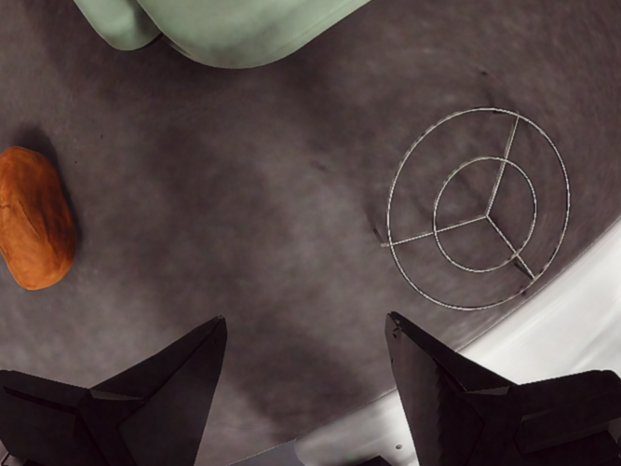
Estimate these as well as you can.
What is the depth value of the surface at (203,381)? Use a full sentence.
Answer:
Seen from the camera, the surface at (203,381) lies at a depth of 10.0 cm.
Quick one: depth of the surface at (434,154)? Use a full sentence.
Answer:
The camera is separated from the surface at (434,154) by 19.0 cm.
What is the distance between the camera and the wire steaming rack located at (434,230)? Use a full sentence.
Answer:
The distance from the camera to the wire steaming rack located at (434,230) comes out to 17.0 cm.
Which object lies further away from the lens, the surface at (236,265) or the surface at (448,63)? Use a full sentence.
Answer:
Depth comparison of the surface at (236,265) and the surface at (448,63): the farther is the surface at (236,265).
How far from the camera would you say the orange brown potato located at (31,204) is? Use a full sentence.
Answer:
The orange brown potato located at (31,204) has a depth from the camera of 16.6 cm.
